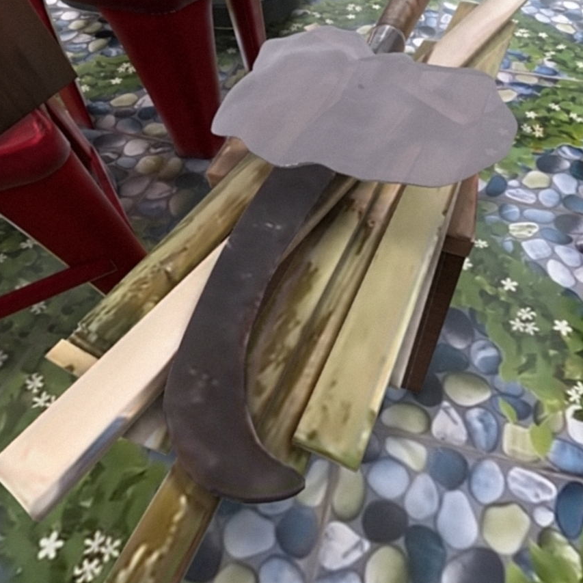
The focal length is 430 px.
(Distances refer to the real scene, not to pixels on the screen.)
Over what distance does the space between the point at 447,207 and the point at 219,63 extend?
0.81 m

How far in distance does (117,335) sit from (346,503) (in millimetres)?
310

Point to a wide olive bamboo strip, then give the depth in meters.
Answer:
[391, 270], 0.272 meters

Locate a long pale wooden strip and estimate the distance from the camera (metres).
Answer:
(64, 460), 0.229 metres

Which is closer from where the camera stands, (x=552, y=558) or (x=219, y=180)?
(x=219, y=180)

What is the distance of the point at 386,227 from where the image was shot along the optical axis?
0.996 feet

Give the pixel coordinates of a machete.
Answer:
[197,402]

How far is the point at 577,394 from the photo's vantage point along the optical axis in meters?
0.49

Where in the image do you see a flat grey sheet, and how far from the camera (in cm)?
(314, 110), 26.7 cm

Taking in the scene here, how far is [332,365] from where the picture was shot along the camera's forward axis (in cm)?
24.3

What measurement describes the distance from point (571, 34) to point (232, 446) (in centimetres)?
121.9

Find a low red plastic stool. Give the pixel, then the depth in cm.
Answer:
[52, 191], 46.4 cm

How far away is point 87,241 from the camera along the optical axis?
0.53 m

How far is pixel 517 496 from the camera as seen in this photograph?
1.446 feet

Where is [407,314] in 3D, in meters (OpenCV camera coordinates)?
(0.072, 0.014, 0.256)

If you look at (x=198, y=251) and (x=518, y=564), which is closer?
(x=198, y=251)

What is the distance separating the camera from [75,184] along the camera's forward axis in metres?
0.48

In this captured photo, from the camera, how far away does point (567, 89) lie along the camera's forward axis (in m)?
0.81

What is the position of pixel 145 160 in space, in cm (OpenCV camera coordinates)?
(-25.1, -23.1, 76.6)

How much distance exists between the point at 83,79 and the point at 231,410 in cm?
94.2

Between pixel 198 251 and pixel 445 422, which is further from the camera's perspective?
pixel 445 422

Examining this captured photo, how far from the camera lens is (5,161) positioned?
424 millimetres
